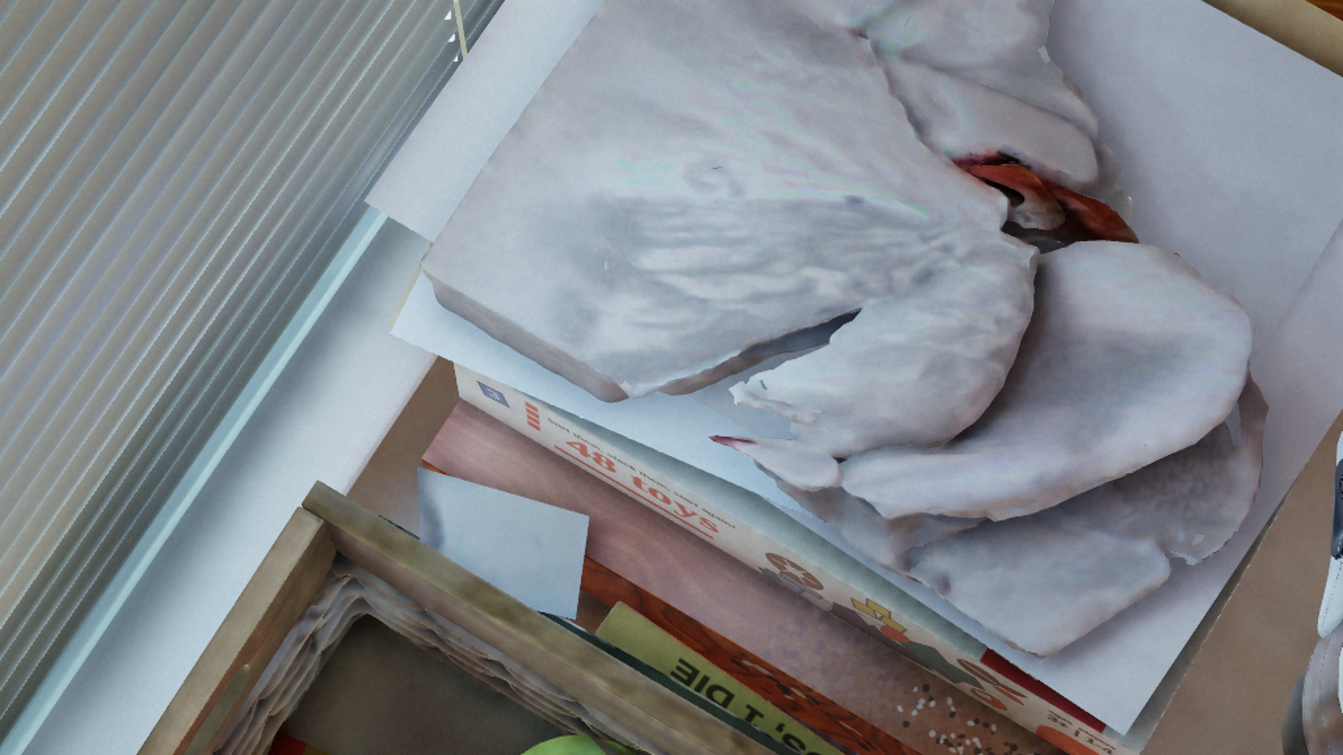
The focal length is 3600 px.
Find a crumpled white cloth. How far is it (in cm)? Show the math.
Pixel: (1007, 350)
Edge pixels: (569, 47), (1262, 461)
Apparent span = sqrt((1262 - 569)^2 + (461 - 47)^2) = 807 px
Actual span ≈ 26.7 cm
Depth = focal length * actual span / apparent span = 3600 * 26.7 / 807 = 119.1 cm
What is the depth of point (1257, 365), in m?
1.207
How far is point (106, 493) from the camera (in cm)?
115.2
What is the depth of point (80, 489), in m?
1.130
